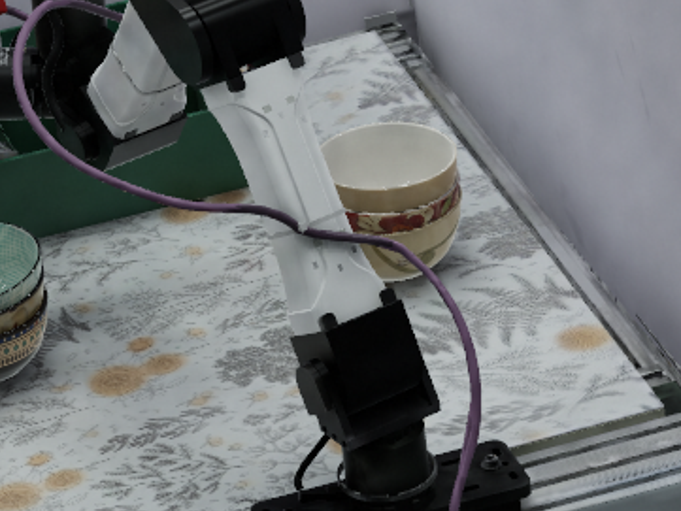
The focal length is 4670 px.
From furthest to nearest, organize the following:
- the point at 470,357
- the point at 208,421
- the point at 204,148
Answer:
the point at 204,148, the point at 208,421, the point at 470,357

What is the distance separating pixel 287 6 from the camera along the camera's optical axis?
3373mm

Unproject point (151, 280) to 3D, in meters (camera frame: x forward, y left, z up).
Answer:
(3.799, 0.154, -0.020)

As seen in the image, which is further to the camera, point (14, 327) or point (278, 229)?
point (14, 327)

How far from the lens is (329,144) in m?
3.758

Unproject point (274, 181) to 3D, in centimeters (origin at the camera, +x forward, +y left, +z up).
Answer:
(336.5, 4.8, 5.3)

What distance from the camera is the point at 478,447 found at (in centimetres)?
348.4

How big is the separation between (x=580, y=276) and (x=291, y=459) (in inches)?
13.78

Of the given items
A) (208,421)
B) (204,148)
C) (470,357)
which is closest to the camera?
(470,357)

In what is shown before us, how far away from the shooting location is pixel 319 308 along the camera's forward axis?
336.6cm

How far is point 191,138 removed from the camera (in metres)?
3.868

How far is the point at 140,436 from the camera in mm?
3591

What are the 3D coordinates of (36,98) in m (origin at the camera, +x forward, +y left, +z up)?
(3.652, 0.238, 0.123)

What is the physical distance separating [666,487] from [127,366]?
475mm

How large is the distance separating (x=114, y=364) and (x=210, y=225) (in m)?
0.222

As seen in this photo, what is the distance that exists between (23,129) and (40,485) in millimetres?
491

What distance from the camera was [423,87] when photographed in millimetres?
4090

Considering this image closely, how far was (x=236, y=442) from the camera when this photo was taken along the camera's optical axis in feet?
11.710

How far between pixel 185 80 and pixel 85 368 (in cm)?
38.8

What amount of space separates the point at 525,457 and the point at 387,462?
0.534ft

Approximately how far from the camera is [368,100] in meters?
4.028

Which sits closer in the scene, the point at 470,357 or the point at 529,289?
the point at 470,357

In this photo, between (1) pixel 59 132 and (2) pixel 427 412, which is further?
(1) pixel 59 132
